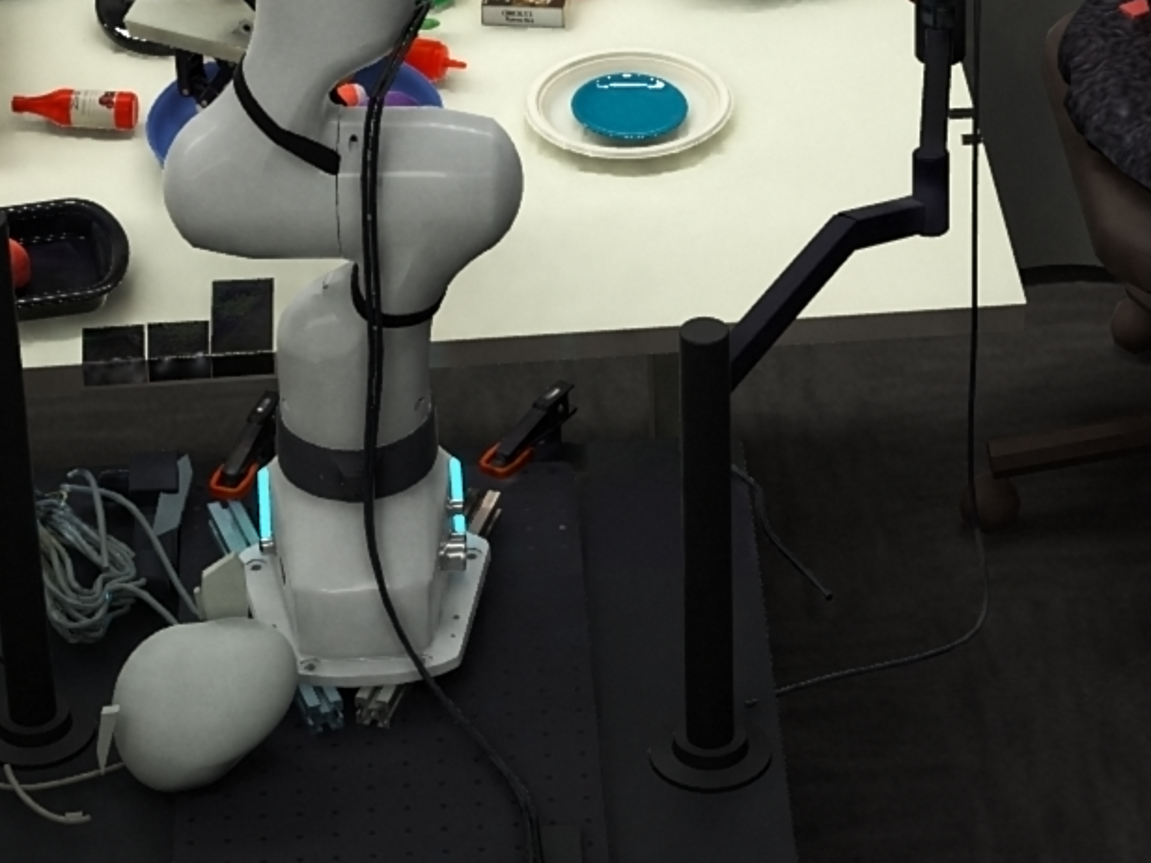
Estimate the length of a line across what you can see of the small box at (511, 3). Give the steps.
Real span ≈ 7.7 cm
Edge pixels: (481, 2), (568, 5)
Apparent span = sqrt((568 - 481)^2 + (5 - 2)^2) = 87 px
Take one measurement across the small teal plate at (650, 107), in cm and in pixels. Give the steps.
Real span ≈ 10.0 cm
Edge pixels: (570, 106), (688, 106)
Apparent span = 688 - 570 = 118 px
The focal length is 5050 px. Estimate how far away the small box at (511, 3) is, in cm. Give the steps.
Depth = focal length * real span / apparent span = 5050 * 7.7 / 87 = 447.0 cm
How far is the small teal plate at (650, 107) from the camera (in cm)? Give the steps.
Depth = focal length * real span / apparent span = 5050 * 10.0 / 118 = 428.0 cm
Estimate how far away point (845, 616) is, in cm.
497.7
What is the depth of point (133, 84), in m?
4.370
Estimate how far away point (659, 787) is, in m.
3.604
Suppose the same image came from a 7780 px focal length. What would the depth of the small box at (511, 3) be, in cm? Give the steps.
Depth = focal length * real span / apparent span = 7780 * 7.7 / 87 = 688.6 cm
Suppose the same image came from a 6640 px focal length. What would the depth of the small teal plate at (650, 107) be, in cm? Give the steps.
Depth = focal length * real span / apparent span = 6640 * 10.0 / 118 = 562.7 cm
